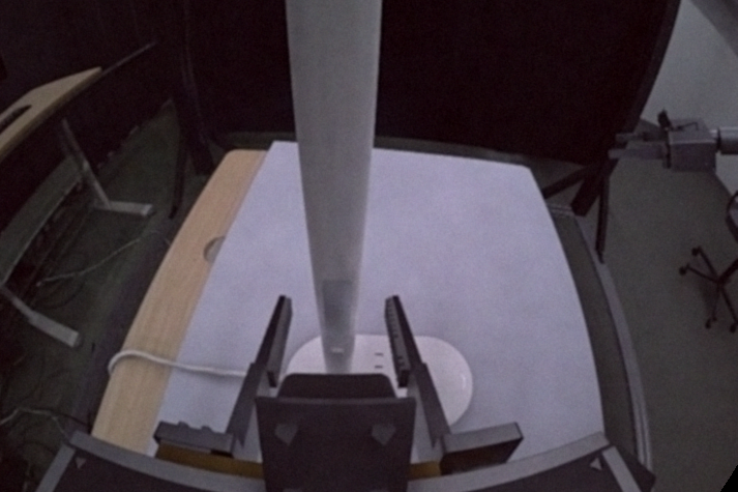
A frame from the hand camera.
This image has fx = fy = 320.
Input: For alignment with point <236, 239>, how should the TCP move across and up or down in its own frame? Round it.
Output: left by 14 cm; down by 7 cm
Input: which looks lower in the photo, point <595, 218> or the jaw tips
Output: the jaw tips
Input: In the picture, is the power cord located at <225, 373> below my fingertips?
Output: yes
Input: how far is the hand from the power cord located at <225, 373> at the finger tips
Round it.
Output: 19 cm
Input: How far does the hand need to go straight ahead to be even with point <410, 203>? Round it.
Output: 31 cm
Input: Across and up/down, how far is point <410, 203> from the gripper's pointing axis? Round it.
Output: right by 11 cm; down by 3 cm
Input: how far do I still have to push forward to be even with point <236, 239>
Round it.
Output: 25 cm
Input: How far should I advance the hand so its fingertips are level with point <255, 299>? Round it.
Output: 16 cm
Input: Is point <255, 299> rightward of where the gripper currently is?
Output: no
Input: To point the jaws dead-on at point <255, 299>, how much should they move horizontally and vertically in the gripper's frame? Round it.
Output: left by 10 cm; down by 11 cm
